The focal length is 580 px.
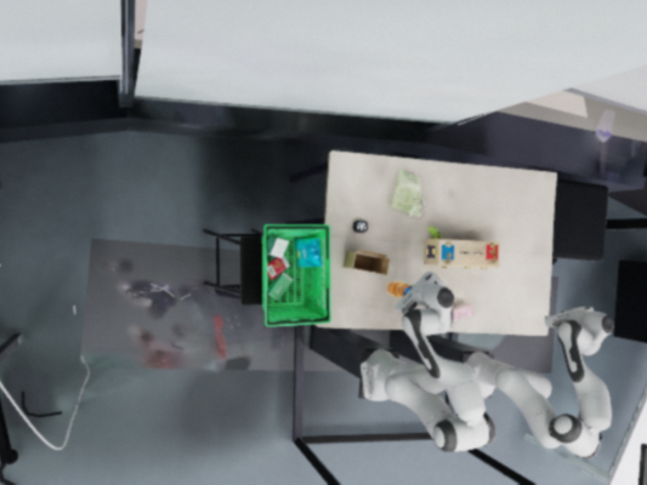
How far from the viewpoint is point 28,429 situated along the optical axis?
9.290ft

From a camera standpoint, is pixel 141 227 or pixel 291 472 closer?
pixel 141 227

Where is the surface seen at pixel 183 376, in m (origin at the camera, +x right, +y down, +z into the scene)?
(-0.736, 0.707, 3.064)

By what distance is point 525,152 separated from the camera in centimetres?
333.2

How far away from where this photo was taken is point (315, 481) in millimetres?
3300

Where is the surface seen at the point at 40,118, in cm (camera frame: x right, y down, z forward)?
(-122.2, -53.8, 252.5)

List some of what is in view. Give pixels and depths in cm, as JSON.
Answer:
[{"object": "wooden latch toy box", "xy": [471, 252], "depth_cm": 254.4}, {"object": "black stool", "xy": [253, 278], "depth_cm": 247.7}, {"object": "brown cardboard box", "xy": [357, 263], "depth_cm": 254.5}, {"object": "green basket", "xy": [317, 287], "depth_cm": 244.5}, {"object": "light green cloth", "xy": [408, 193], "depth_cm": 258.6}, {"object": "blue packet", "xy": [307, 255], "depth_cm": 243.8}]

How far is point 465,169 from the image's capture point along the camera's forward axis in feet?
8.930

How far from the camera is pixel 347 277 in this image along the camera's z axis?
253.4 centimetres

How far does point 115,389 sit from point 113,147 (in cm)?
123.1

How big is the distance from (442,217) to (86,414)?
2006 millimetres

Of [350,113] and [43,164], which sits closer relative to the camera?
[350,113]

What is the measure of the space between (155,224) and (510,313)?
6.062ft

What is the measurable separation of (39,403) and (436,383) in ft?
6.379

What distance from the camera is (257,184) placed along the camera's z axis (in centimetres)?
318.4

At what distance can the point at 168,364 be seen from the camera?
3.038 meters

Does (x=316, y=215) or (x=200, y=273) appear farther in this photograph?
(x=316, y=215)

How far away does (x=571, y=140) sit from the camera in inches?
135.36
